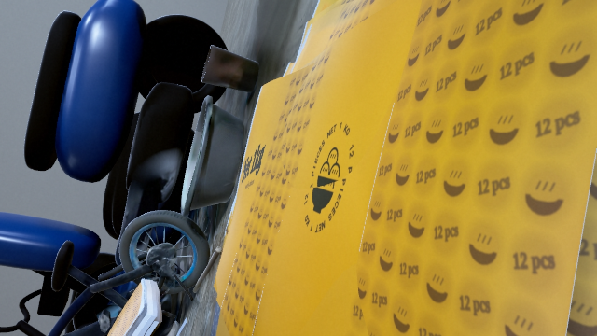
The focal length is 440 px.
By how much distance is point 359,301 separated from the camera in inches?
12.99

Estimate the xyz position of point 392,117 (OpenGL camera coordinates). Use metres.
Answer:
(0.072, 0.039, -0.341)

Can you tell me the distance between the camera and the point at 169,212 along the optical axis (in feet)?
5.088

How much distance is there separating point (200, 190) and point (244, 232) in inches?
26.50

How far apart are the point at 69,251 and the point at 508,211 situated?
1.757 m

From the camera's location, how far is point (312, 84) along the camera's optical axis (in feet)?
1.889

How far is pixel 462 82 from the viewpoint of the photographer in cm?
25.4

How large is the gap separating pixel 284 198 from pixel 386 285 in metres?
0.275

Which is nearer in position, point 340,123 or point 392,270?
point 392,270

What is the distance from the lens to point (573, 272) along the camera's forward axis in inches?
6.71

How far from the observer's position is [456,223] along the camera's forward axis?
23.7 centimetres

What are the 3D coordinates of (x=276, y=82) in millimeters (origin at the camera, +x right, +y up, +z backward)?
(-39, 153, -796)

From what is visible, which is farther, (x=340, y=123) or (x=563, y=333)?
(x=340, y=123)

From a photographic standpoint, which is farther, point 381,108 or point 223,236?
point 223,236

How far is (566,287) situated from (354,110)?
0.867 ft

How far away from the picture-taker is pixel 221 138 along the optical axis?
4.356ft

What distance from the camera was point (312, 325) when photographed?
39.7 cm
